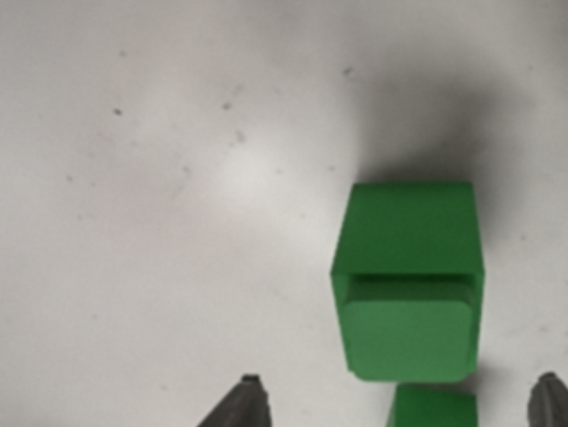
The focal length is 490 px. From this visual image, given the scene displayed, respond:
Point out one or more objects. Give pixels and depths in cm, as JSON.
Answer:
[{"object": "green notched toy brick", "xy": [403, 320], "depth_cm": 9.6}]

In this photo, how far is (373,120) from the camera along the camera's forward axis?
0.397ft

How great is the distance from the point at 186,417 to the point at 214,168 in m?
0.13

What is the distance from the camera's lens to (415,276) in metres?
0.10

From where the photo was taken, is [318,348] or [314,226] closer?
[314,226]

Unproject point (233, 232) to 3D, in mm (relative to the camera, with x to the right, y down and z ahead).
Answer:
(-15, 5, 150)

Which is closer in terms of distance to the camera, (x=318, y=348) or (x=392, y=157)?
(x=392, y=157)

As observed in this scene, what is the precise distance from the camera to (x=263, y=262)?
154 mm

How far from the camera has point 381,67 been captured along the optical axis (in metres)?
0.11

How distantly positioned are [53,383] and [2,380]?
4.3 cm

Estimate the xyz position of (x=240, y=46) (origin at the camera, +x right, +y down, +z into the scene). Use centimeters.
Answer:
(-1.2, -4.1, 11.9)

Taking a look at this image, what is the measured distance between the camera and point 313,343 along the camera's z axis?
0.17 m

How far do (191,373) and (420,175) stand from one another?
126 mm

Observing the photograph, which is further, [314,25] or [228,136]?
[228,136]

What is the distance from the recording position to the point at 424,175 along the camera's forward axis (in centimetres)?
12.5

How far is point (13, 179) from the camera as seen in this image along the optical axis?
0.518 ft

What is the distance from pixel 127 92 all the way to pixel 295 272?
0.243 feet

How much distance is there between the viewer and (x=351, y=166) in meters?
0.13
